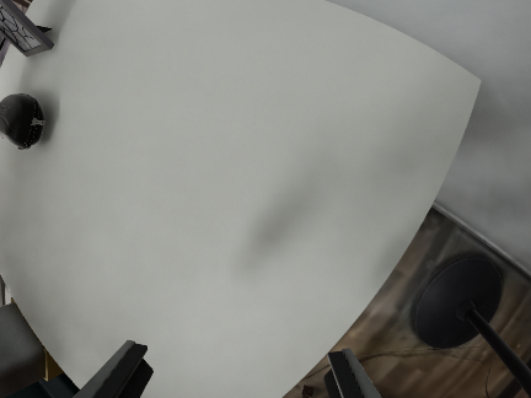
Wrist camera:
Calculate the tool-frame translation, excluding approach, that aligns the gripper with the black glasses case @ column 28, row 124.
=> Left: 271 mm, then up: 159 mm
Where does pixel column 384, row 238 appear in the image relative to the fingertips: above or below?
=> Above
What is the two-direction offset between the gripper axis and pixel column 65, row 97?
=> Left: 235 mm, then up: 195 mm
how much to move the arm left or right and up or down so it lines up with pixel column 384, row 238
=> Right: 97 mm, then up: 53 mm
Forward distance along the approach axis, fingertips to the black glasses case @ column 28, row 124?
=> Approx. 103 mm
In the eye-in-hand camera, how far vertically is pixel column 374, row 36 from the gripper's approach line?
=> Up: 203 mm
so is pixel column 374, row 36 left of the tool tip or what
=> Nope
